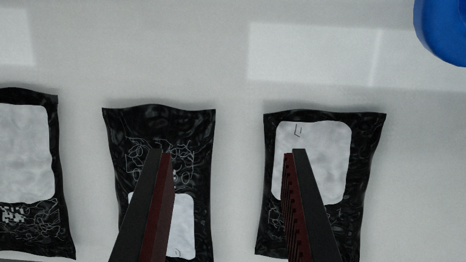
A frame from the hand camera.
you're the gripper. is the spot at pixel column 133, row 168 less than 0.1 metres from your fingertips? Write 1 for yes and 0 for no.
Answer: 0
remaining end effector advance to the spot at pixel column 22, row 162?
Answer: ~0.114 metres.
Quick one: lateral offset from the jaws to the spot at pixel column 346, row 242?
Answer: Right by 0.087 metres.
How far forward along the approach axis does the spot at pixel column 346, row 242 sit relative to the gripper's fingertips?
Answer: ~0.099 metres.
Side offset from my fingertips to the spot at pixel column 22, row 162?
Answer: Left by 0.143 metres.
